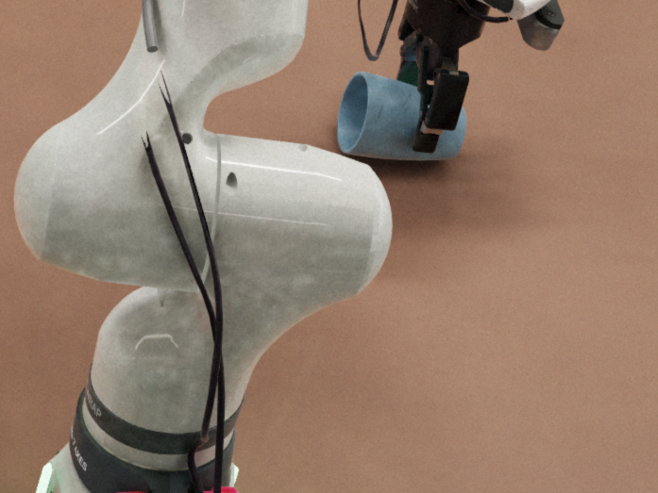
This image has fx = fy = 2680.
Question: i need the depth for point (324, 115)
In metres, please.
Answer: Approximately 2.57 m

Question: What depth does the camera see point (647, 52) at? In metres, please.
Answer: Approximately 2.79 m

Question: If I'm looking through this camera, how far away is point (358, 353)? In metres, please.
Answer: Approximately 2.31 m

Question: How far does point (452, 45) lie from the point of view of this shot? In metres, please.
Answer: Approximately 2.43 m

